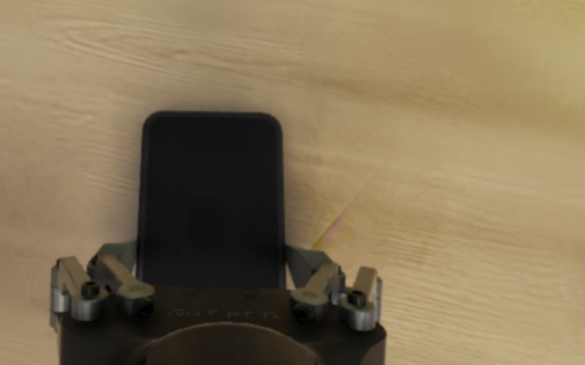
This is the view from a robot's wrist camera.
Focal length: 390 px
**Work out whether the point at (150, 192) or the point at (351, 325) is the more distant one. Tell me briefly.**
My answer is the point at (150, 192).

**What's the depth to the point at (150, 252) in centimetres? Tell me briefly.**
Somewhere near 20.2 cm.

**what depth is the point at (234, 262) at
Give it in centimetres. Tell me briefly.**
Looks like 21.3 cm.

